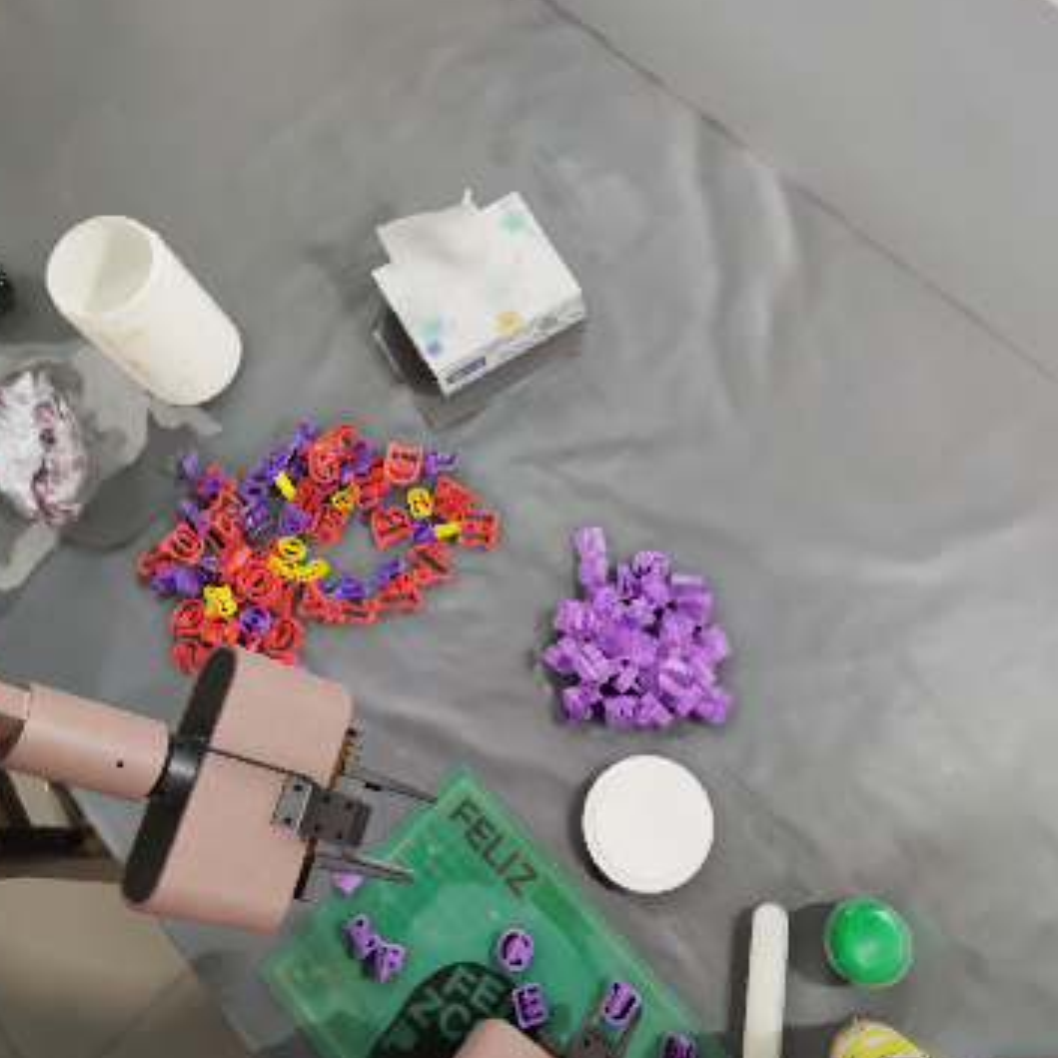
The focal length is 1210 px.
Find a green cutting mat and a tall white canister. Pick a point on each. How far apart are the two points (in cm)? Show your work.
Green cutting mat: pixel (555, 921), depth ≈ 93.6 cm
Tall white canister: pixel (121, 295), depth ≈ 109.0 cm
Gap in the image plane ≈ 63.2 cm
Depth gap = 109.0 - 93.6 = 15.4 cm
Total distance = sqrt(gap in the image plane^2 + depth gap^2) = sqrt(63.2^2 + 15.4^2) = 65.0 cm
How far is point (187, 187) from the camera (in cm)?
122.2
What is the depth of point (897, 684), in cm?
97.2
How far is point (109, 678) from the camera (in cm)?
104.9
